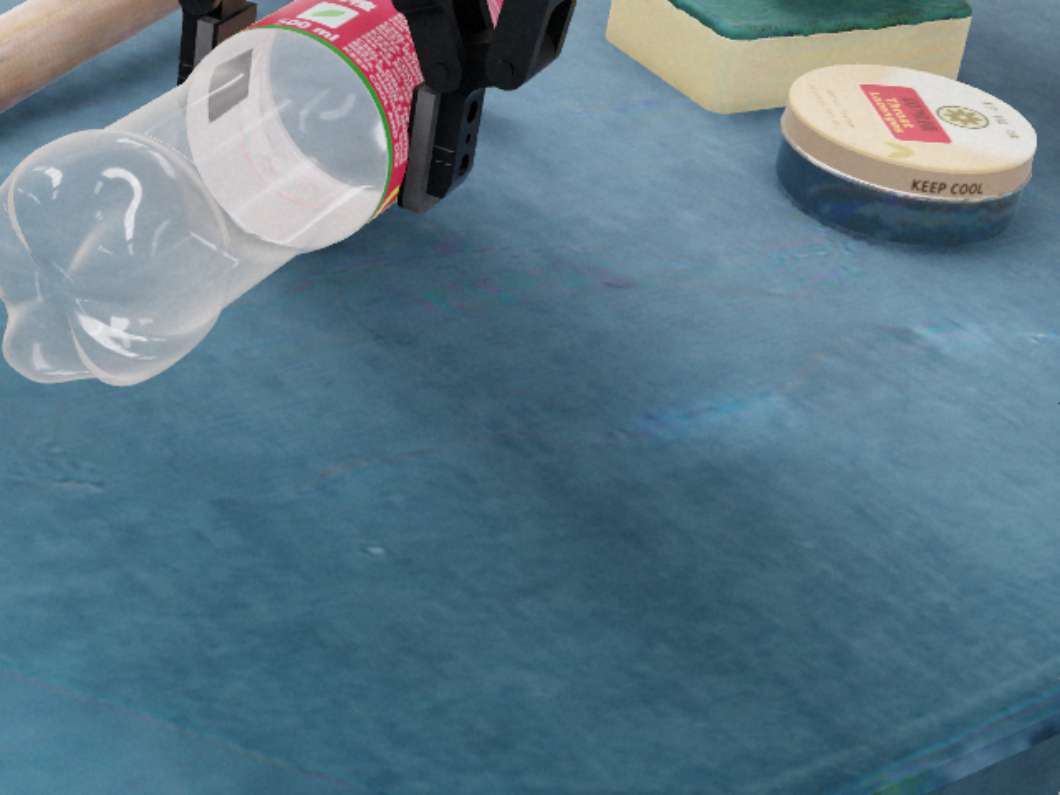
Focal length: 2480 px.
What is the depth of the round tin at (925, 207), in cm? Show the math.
Real size ≈ 7.2 cm
Endpoints: (776, 173), (1008, 227)
Size in the image = √((1008 − 776)² + (227 − 173)²) = 238 px
Depth = focal length × real size / size in the image = 2480 × 7.2 / 238 = 75.0 cm
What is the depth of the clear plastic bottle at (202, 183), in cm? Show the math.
Real size ≈ 5.3 cm
Endpoints: (154, 100), (259, 282)
Size in the image = √((259 − 154)² + (282 − 100)²) = 210 px
Depth = focal length × real size / size in the image = 2480 × 5.3 / 210 = 62.6 cm
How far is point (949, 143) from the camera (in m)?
0.75
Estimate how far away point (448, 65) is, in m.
0.66
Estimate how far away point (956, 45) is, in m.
0.85
